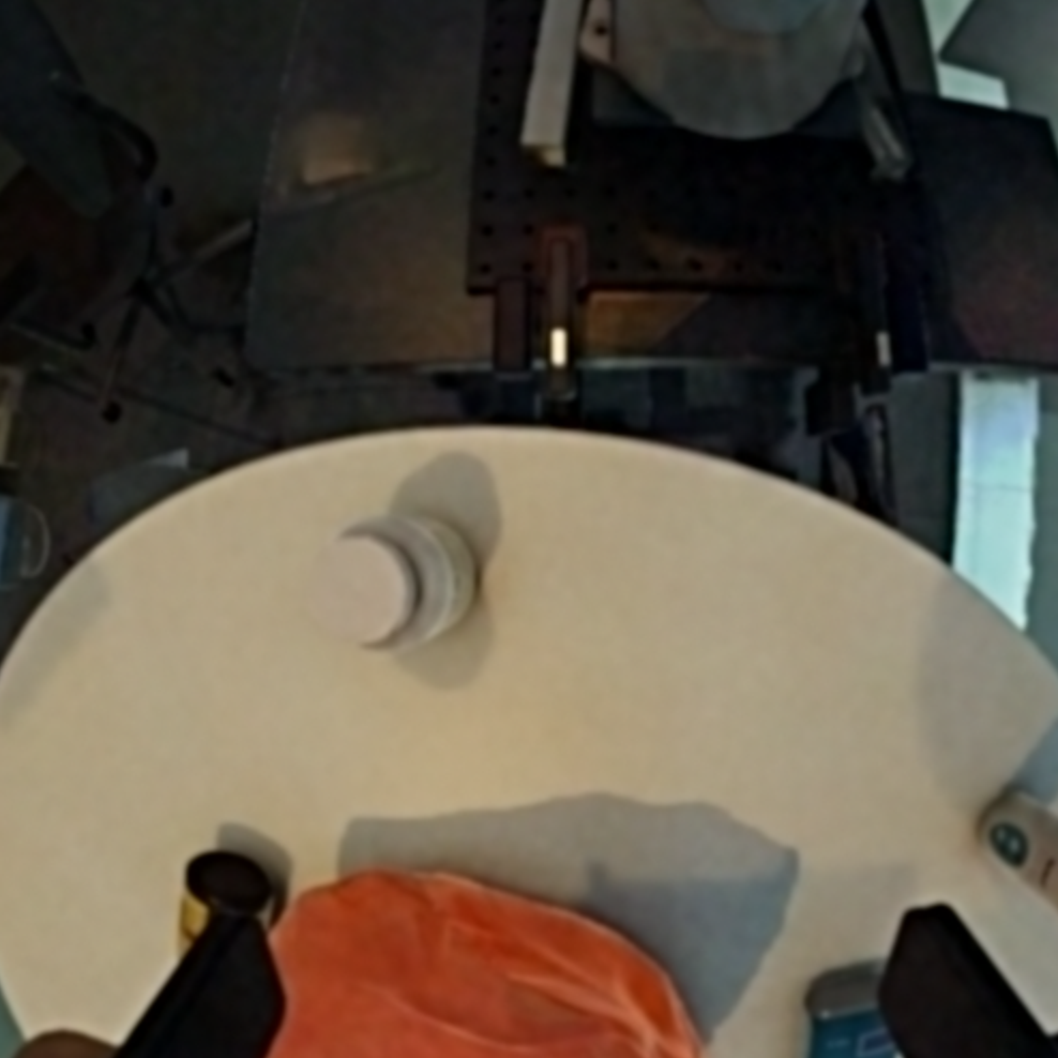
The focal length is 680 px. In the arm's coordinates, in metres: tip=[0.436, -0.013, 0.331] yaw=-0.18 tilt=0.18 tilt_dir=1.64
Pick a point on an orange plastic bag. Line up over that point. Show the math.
Orange plastic bag: pixel (440, 1007)
Spot straight below the gripper: (597, 651)
Gap right in the image: about -0.066 m
Gap up in the image: about -0.155 m
Image right, in the arm's axes = (cos(yaw), sin(yaw)) = (cos(-0.18), sin(-0.18)) = (0.984, -0.179)
Image up, in the arm's axes = (-sin(yaw), cos(yaw)) = (0.179, 0.984)
Move = gap right * image right + gap up * image up = -0.066 * (0.984, -0.179) + (-0.155) * (0.179, 0.984) = (-0.093, -0.141) m
Target = tip + move = (0.436, -0.013) + (-0.093, -0.141) = (0.343, -0.154) m
Distance to move = sqrt((-0.093)^2 + (-0.141)^2) = 0.169 m
Lined up before moving (within 0.02 m)? 0.169 >= 0.02, so no
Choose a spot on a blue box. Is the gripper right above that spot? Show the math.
Blue box: pixel (847, 1007)
Spot straight below the gripper: (597, 651)
Gap right in the image: about 0.140 m
Gap up in the image: about -0.211 m
Image right, in the arm's axes = (cos(yaw), sin(yaw)) = (cos(-0.18), sin(-0.18)) = (0.984, -0.179)
Image up, in the arm's axes = (-sin(yaw), cos(yaw)) = (0.179, 0.984)
Move = gap right * image right + gap up * image up = 0.140 * (0.984, -0.179) + (-0.211) * (0.179, 0.984) = (0.100, -0.233) m
Target = tip + move = (0.436, -0.013) + (0.100, -0.233) = (0.536, -0.246) m
Distance to move = sqrt(0.100^2 + (-0.233)^2) = 0.254 m
Lined up (within 0.02 m)? 0.254 >= 0.02, so no
